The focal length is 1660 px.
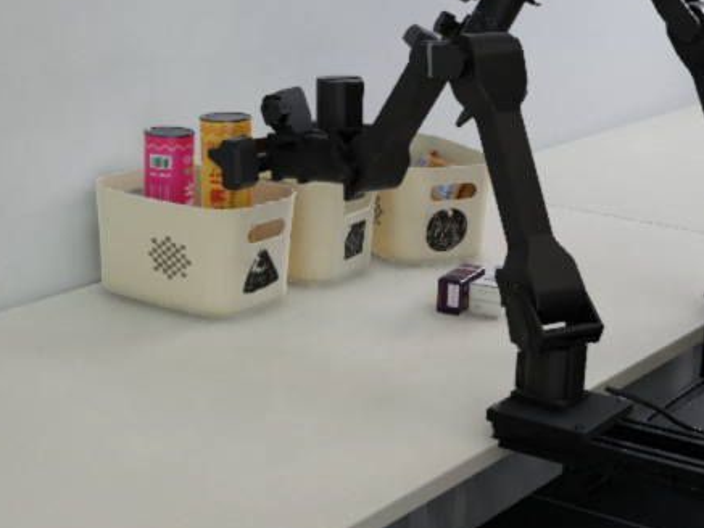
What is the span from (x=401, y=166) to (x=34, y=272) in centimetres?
52.1

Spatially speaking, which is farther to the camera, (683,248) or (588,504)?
(588,504)

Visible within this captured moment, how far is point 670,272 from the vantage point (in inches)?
94.99

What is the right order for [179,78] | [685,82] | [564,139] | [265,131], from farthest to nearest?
[685,82]
[564,139]
[265,131]
[179,78]

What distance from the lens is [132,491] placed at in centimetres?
156.8

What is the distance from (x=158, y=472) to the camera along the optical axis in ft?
5.30

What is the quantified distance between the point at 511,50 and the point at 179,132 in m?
0.58

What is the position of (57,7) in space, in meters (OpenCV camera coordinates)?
(-0.376, -0.327, 2.117)

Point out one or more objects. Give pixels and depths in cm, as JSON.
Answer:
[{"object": "purple drink carton", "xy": [447, 295], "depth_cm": 215.7}, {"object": "cream bin", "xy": [144, 242], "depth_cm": 212.8}]

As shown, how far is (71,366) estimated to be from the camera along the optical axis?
6.261ft

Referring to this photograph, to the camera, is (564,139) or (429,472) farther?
(564,139)

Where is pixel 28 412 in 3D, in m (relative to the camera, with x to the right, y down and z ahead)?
(-0.344, 0.158, 1.758)

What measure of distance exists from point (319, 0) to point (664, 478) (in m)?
1.19

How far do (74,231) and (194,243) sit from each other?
8.20 inches

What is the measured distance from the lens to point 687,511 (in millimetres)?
3454

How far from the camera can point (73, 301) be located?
2.15 meters

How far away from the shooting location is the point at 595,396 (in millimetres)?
1778

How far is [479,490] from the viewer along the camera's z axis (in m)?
3.31
